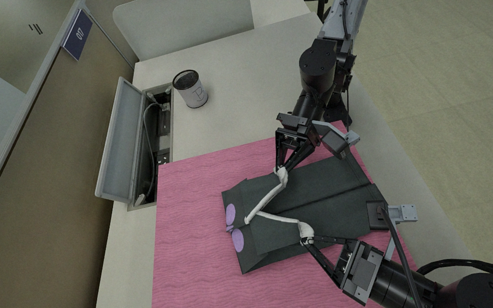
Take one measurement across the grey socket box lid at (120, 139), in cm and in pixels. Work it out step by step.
True size ≈ 10.4 cm
Opposite edges: (106, 136), (137, 143)
Size in pixels = √((137 − 106)² + (143 − 136)²) = 32 px
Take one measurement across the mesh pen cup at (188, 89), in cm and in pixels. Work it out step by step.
True size ≈ 8.3 cm
Opposite edges: (180, 94), (201, 83)
Size in pixels = √((201 − 180)² + (94 − 83)²) = 24 px
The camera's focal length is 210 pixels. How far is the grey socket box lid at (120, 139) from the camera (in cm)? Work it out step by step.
Depth = focal length × true size / size in pixels = 210 × 10.4 / 32 = 68.2 cm
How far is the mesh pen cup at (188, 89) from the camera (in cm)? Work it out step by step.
Depth = focal length × true size / size in pixels = 210 × 8.3 / 24 = 72.6 cm
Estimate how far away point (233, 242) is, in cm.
41.8
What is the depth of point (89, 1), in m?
0.814
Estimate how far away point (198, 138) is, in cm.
69.8
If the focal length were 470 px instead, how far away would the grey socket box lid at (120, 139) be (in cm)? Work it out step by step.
Depth = focal length × true size / size in pixels = 470 × 10.4 / 32 = 152.8 cm
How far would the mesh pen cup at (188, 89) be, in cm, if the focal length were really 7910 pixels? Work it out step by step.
Depth = focal length × true size / size in pixels = 7910 × 8.3 / 24 = 2735.5 cm
